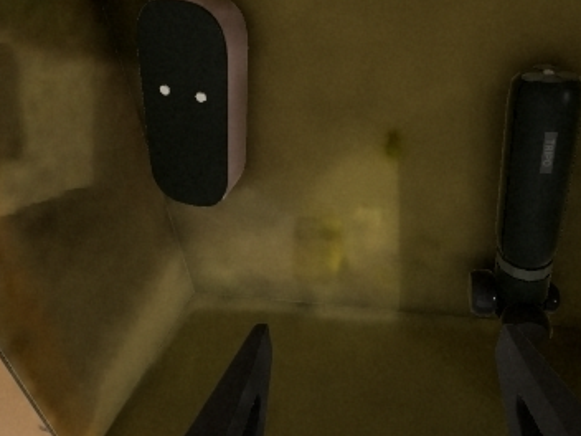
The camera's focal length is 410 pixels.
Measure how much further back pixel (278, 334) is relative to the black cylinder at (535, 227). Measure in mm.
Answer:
110 mm
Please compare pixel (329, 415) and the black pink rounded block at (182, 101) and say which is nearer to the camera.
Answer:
The black pink rounded block at (182, 101)
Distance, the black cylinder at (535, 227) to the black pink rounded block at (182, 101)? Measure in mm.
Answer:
177 mm
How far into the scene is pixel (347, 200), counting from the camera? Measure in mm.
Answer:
243 mm
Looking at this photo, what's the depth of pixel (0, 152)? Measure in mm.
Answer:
181 mm
